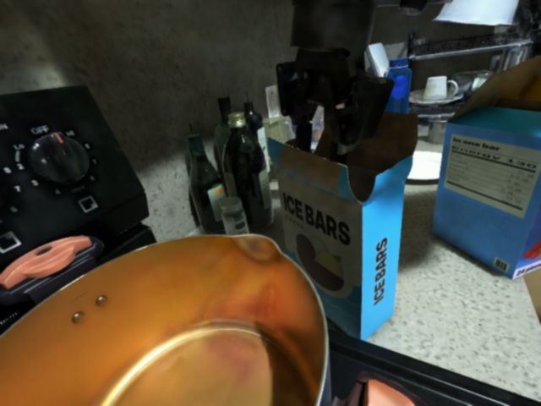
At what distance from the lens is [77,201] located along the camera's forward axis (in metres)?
0.29

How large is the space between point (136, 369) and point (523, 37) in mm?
1436

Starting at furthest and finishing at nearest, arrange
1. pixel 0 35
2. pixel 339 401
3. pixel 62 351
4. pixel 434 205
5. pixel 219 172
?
pixel 219 172
pixel 434 205
pixel 0 35
pixel 62 351
pixel 339 401

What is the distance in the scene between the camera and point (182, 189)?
0.59m

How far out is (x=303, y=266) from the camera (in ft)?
1.25

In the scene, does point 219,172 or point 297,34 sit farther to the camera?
point 219,172

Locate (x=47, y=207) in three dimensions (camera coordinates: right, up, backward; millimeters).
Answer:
(-221, -5, -265)

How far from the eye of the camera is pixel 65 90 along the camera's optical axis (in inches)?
11.35

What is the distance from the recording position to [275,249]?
23.4cm

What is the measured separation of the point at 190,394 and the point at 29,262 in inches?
7.21

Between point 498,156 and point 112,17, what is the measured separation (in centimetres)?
61.2

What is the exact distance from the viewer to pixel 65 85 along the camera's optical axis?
0.38 m

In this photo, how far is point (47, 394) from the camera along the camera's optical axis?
8.26 inches

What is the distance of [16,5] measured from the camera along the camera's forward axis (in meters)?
0.33

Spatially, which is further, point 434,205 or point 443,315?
point 434,205

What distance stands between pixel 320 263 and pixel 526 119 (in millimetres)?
319

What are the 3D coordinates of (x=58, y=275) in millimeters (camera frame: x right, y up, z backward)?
(-177, -60, -222)
